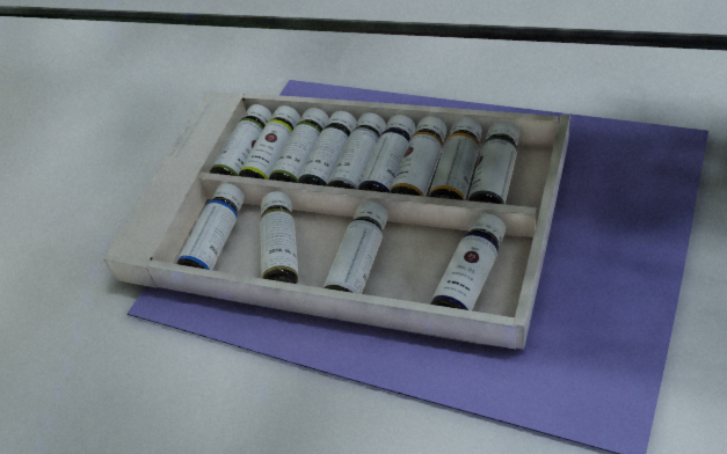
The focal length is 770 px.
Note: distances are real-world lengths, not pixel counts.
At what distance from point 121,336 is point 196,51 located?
32.4 cm

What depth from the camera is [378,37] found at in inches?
27.43

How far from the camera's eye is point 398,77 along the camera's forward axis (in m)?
0.655

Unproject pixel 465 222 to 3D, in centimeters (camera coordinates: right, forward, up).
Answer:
(6.7, 51.9, 0.2)

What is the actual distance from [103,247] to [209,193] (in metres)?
0.090

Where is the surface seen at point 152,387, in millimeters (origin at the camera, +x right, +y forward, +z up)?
(-135, 477, -103)

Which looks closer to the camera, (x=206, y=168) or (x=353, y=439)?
(x=353, y=439)

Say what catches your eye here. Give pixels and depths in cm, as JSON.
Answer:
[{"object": "purple sheet", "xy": [602, 307], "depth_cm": 47.3}]

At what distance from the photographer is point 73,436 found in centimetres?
46.0

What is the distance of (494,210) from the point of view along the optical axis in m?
0.502

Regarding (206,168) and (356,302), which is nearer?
(356,302)

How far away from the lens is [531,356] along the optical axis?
1.497ft

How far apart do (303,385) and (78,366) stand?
0.516 ft

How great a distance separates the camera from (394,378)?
1.498 feet

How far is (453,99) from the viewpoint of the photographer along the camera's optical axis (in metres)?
0.626

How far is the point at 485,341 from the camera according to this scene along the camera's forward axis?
459 millimetres

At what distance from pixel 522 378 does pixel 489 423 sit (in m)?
0.033

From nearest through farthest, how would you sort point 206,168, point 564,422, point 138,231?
point 564,422 → point 138,231 → point 206,168
